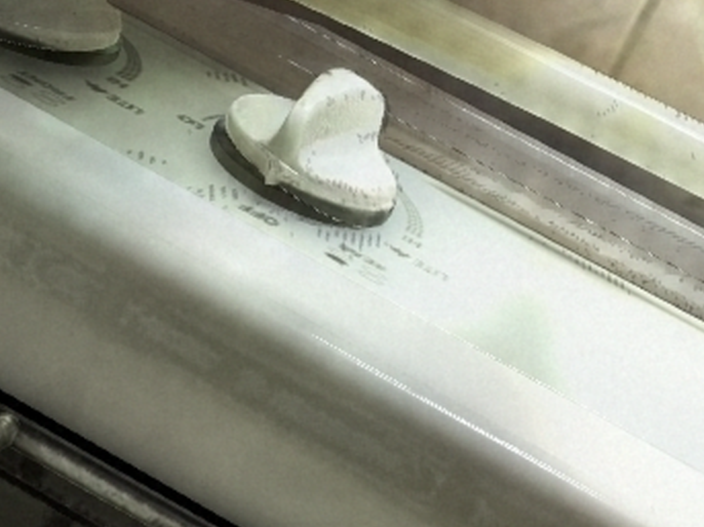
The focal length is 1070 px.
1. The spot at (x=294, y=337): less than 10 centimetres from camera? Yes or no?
No
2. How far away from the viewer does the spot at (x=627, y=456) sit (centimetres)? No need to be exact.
22 centimetres
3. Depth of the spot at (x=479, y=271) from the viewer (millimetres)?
279 millimetres
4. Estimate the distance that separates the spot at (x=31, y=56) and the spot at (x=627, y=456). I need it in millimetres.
176 millimetres
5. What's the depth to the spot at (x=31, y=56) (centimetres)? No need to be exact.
28 centimetres
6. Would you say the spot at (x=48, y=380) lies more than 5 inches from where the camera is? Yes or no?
Yes
